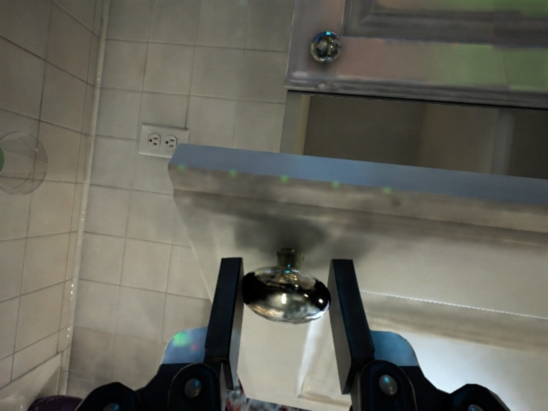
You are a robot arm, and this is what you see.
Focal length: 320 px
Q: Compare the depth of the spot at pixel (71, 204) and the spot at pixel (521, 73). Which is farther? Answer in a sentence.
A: Of the two, the spot at pixel (71, 204) and the spot at pixel (521, 73), the farther is the spot at pixel (71, 204).
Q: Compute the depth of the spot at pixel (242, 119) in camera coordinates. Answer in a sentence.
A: The spot at pixel (242, 119) is at a depth of 70.5 cm.
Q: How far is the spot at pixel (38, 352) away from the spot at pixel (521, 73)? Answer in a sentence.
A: In the real scene, the spot at pixel (38, 352) and the spot at pixel (521, 73) are separated by 94.7 cm, point to point.
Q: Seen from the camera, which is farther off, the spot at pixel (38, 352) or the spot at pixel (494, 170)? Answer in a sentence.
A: Comparing the spot at pixel (494, 170) and the spot at pixel (38, 352), the more distant object is the spot at pixel (38, 352).
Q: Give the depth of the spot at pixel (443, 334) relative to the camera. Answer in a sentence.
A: The range from the camera to the spot at pixel (443, 334) is 16.1 cm.
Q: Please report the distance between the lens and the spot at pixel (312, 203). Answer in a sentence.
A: The spot at pixel (312, 203) sits 10.8 cm from the camera.
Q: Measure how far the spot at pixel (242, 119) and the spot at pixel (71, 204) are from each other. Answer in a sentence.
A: The straight-line distance between the spot at pixel (242, 119) and the spot at pixel (71, 204) is 42.4 cm.
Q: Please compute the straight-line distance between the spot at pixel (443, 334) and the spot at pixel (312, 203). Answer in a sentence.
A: Going straight from the spot at pixel (443, 334) to the spot at pixel (312, 203) covers 11.0 cm.
